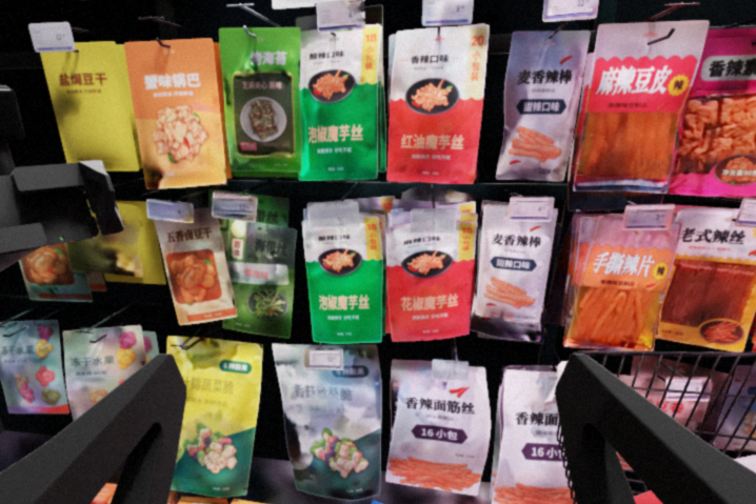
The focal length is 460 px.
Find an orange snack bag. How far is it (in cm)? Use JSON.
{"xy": [164, 122], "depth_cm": 88.9}
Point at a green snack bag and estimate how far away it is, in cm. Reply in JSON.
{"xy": [347, 297], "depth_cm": 99.4}
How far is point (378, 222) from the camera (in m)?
0.93
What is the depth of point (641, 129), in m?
0.84
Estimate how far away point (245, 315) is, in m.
1.11
